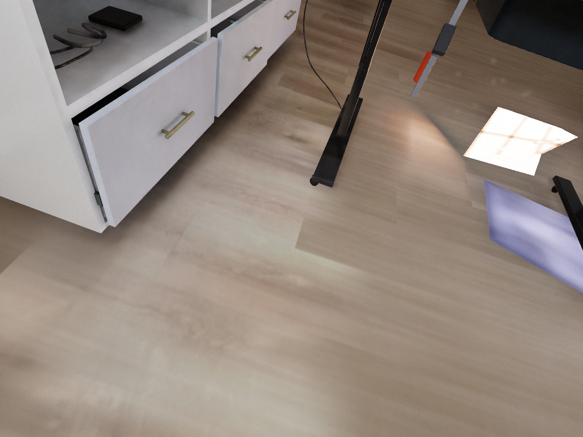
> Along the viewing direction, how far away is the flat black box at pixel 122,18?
That's 760 millimetres.
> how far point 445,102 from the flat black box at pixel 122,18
I'd say 1684 millimetres.
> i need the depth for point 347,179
It's about 1199 millimetres away.
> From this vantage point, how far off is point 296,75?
Estimated at 1670 millimetres.
